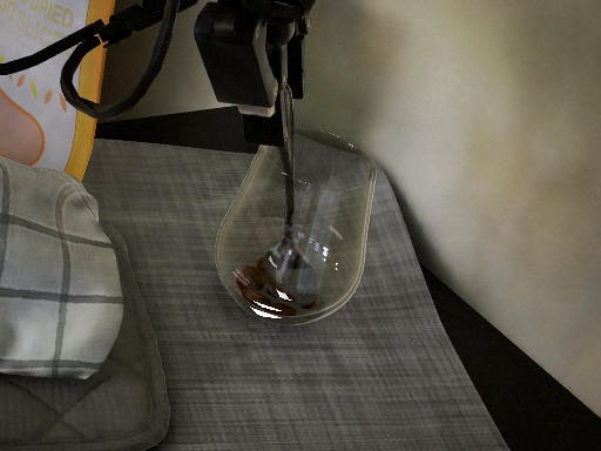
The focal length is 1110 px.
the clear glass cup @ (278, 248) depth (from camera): 25.0 inches
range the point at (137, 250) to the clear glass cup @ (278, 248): 4.8 inches
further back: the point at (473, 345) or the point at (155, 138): the point at (155, 138)
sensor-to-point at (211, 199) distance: 31.1 inches
